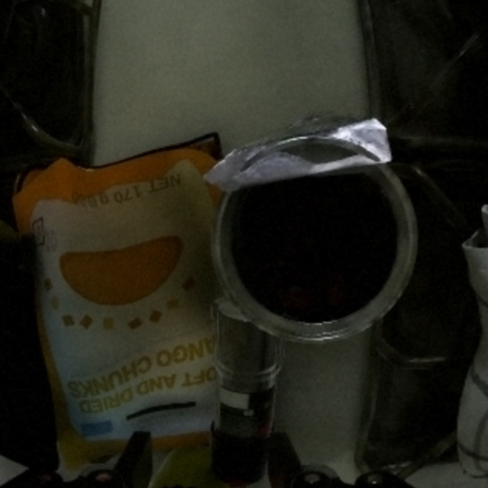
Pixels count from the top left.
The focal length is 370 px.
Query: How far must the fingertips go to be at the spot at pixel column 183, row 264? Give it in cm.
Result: Straight-line range from the fingertips to the spot at pixel column 183, row 264: 9.0 centimeters.
